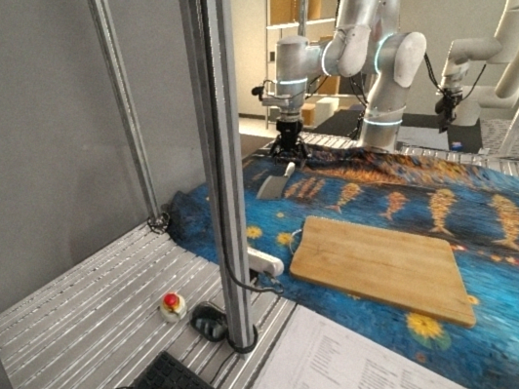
Width across the emergency stop button seen at (176, 309), please. A rough figure will do. Reply in plain English.
Probably around 5cm.

How far is the emergency stop button seen at (176, 309) from me, looking through this camera? A rough figure will do. Reply in plain English.
52cm or so.

The computer mouse seen at (207, 311) from the emergency stop button seen at (176, 309), distance? A rough figure will do. Reply in plain English.
Approximately 7cm.

